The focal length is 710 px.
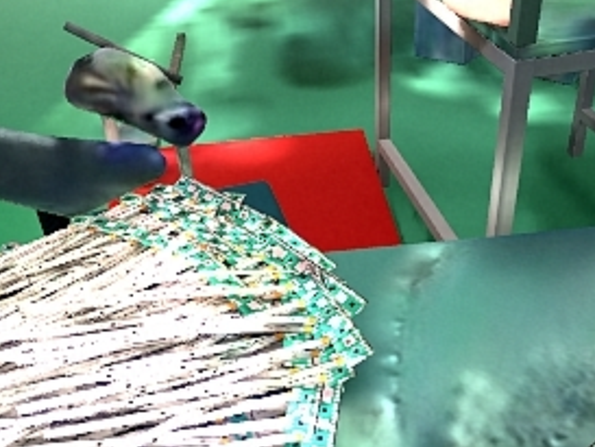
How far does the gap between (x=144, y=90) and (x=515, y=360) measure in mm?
767

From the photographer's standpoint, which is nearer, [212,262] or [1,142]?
[212,262]

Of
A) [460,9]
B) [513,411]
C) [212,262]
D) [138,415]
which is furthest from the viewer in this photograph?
[460,9]

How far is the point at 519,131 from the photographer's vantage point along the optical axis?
54.19 inches

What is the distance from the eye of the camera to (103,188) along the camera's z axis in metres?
0.97

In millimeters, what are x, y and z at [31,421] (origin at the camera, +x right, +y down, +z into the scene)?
(-191, 143, 501)

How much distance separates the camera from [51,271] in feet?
2.29

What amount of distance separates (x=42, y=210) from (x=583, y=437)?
2.513 feet

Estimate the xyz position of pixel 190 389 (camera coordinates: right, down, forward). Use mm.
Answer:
(-81, 126, 531)

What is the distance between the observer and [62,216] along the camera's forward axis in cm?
104.6

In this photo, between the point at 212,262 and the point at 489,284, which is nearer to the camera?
the point at 212,262

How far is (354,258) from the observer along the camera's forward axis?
0.79 meters

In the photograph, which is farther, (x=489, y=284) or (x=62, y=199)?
(x=62, y=199)

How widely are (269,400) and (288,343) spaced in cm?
5.5

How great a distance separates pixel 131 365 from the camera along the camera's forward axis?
0.55 m

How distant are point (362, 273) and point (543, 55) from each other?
746 mm

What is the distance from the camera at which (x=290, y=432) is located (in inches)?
19.30

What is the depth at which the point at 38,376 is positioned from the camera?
1.768ft

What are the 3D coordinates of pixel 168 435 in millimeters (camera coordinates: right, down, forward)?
(-95, 157, 515)

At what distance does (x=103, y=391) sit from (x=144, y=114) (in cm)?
72.5

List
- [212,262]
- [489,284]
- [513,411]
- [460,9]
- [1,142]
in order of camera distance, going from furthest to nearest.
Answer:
[460,9] → [1,142] → [489,284] → [212,262] → [513,411]

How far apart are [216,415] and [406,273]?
0.31 metres

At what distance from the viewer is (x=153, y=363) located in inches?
21.58
